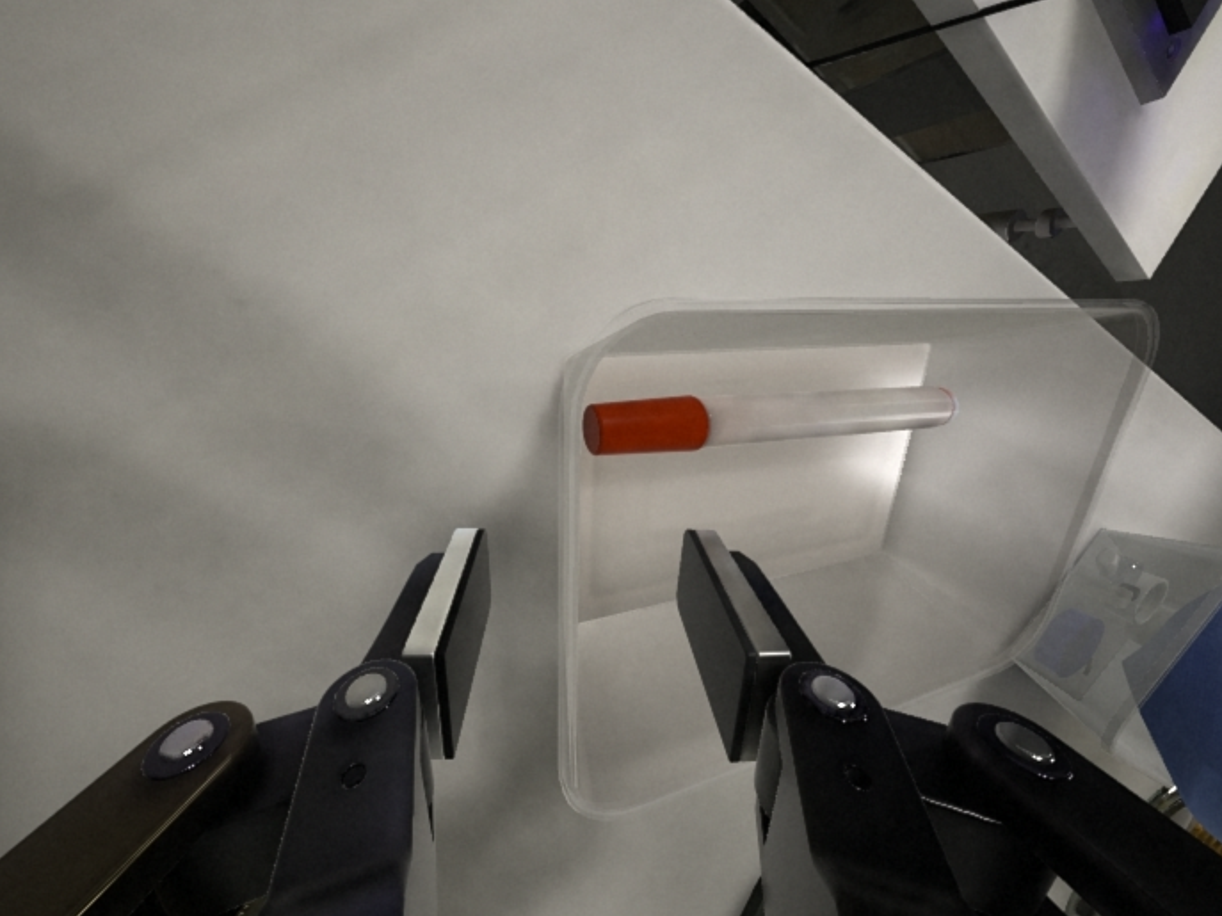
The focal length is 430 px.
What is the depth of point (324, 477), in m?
0.105
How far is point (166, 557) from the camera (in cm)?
9.9
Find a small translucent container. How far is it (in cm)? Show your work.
Location: (1117, 589)
Edge pixels: (1092, 734), (1158, 537)
Size in pixels = sqrt((1158 - 1092)^2 + (734 - 537)^2) = 208 px
Physical size: about 10.4 cm
Depth = focal length * physical size / size in pixels = 430 * 10.4 / 208 = 21.5 cm
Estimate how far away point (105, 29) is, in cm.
7.4
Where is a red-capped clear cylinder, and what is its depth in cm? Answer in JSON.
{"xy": [835, 418], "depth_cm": 12.8}
